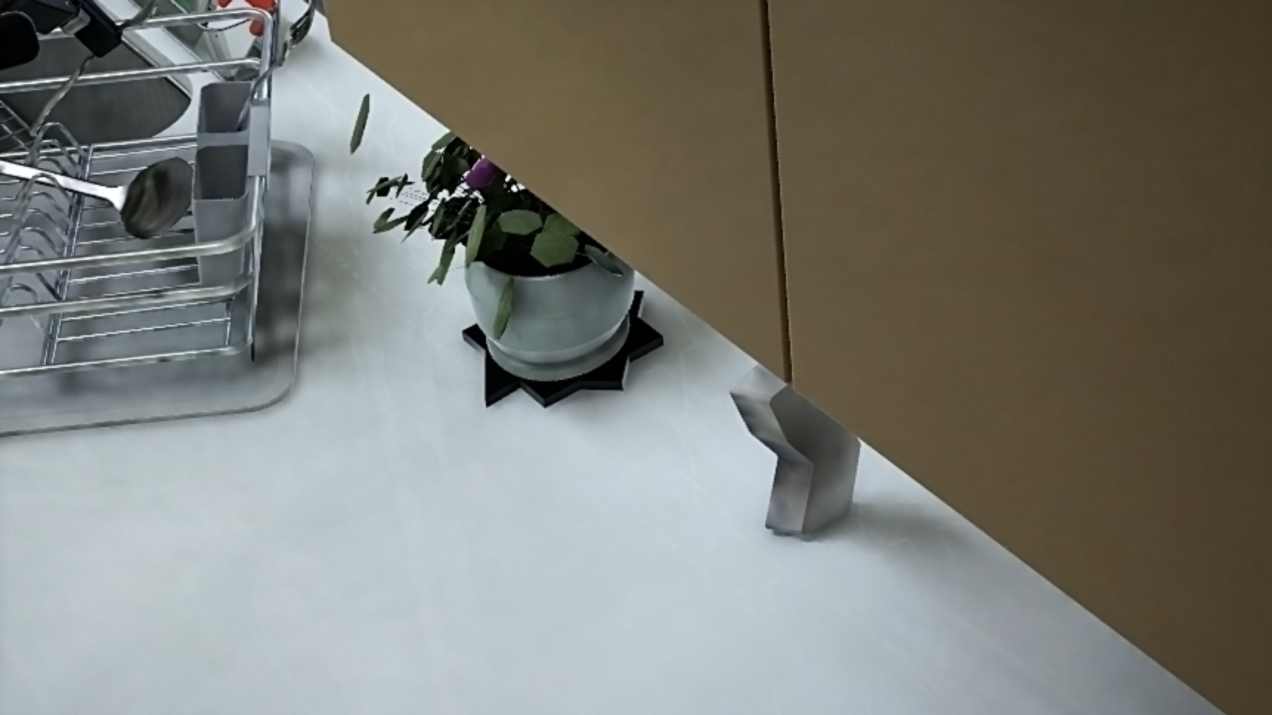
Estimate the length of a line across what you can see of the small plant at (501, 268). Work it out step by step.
True size ≈ 17.5 cm
Edge pixels: (418, 205), (615, 354)
Apparent size = √((615 - 418)² + (354 - 205)²) = 247 px
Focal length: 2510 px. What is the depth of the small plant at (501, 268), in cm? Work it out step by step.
Distance = focal length · true size / apparent size = 2510 · 17.5 / 247 = 177.8 cm
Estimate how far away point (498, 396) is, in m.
1.796
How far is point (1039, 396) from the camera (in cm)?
93.1
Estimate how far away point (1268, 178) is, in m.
0.772
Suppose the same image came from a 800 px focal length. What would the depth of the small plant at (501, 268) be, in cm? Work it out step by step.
Distance = focal length · true size / apparent size = 800 · 17.5 / 247 = 56.7 cm
